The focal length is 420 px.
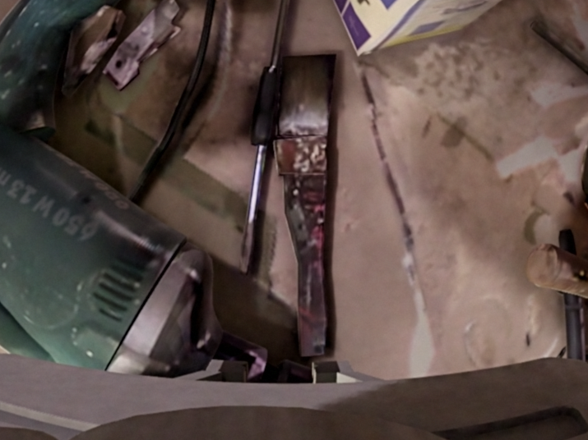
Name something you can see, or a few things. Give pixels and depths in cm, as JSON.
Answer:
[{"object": "small metal latch plate", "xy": [159, 22], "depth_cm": 26.6}, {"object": "screwdriver", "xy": [266, 92], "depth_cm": 26.7}, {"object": "teal electric drill", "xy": [81, 281], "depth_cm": 18.4}, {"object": "paintbrush", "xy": [315, 87], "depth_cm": 27.5}]

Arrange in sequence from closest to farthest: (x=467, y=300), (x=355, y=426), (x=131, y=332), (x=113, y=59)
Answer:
(x=355, y=426)
(x=131, y=332)
(x=113, y=59)
(x=467, y=300)

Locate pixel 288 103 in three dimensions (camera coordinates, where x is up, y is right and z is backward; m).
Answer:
(0.078, -0.004, -0.272)

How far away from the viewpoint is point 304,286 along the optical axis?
274 millimetres

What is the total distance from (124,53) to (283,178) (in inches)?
5.70

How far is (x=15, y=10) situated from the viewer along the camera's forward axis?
213 millimetres

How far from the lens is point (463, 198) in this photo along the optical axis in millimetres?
296

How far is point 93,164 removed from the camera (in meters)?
0.267

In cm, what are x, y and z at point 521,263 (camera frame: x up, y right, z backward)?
(-4.0, 18.3, -30.4)

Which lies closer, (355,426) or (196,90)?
(355,426)

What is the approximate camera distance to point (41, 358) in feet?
0.619

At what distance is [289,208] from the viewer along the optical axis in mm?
272

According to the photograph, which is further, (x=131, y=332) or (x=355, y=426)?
(x=131, y=332)

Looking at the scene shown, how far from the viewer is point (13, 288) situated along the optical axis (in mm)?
183

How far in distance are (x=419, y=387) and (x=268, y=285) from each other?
181mm

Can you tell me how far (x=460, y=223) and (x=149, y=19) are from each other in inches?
10.81

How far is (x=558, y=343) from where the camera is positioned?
311 millimetres

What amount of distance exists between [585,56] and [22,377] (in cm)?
45.8
